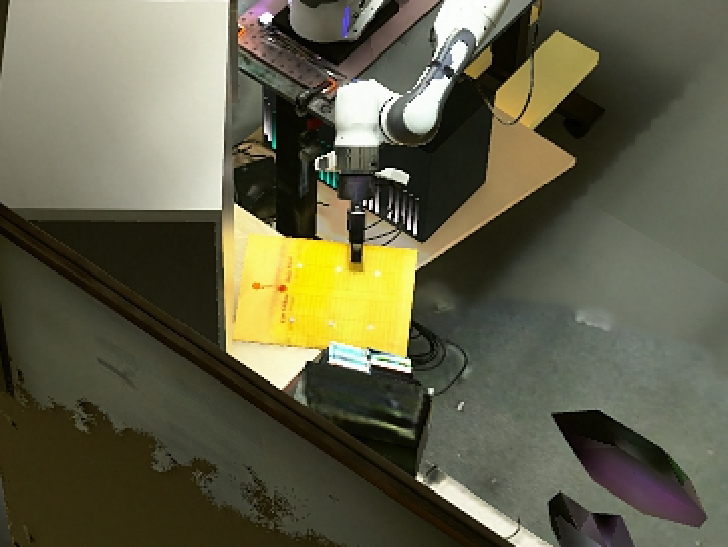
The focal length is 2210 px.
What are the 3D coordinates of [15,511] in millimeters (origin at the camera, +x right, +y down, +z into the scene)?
(-550, 375, 3486)

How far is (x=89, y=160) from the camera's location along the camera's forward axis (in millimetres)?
3608

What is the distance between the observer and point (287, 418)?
2.72 meters

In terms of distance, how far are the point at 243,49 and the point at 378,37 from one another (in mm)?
295

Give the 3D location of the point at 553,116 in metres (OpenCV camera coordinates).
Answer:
(0.498, -0.414, 5.813)

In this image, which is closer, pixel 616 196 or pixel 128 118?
pixel 128 118

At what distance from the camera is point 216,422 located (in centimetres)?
285.2

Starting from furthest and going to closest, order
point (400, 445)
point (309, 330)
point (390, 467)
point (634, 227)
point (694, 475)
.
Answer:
point (634, 227)
point (694, 475)
point (309, 330)
point (400, 445)
point (390, 467)

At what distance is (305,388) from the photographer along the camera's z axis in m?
3.73

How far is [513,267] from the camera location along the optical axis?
18.031ft

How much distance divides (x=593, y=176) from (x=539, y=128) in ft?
0.69

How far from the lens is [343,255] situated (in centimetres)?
433.2

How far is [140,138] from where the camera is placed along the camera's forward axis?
364.1 centimetres

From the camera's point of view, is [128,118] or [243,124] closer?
[128,118]

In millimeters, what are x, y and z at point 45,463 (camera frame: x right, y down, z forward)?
(-472, 281, 3277)

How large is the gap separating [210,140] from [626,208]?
2.19 metres

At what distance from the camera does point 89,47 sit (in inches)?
148.17

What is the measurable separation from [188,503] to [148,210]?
665 mm

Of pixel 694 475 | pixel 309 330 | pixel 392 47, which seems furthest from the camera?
pixel 694 475

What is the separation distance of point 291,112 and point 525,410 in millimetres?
939

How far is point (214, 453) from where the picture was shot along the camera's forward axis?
2.91 meters

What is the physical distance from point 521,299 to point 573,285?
14.0cm
